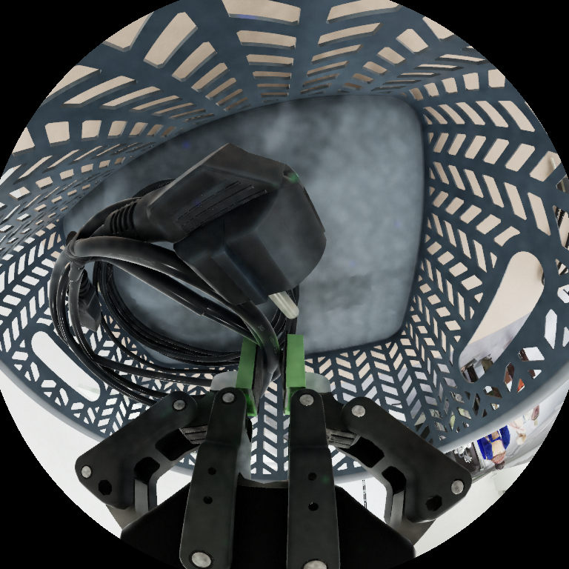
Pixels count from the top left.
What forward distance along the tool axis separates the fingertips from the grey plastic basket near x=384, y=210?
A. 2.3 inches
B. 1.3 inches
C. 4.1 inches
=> B
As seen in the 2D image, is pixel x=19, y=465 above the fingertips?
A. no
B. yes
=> A
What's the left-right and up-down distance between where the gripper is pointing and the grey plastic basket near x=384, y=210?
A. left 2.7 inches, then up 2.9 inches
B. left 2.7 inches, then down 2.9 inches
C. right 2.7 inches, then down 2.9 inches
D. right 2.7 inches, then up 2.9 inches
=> D
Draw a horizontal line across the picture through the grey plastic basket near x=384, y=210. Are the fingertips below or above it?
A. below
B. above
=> A
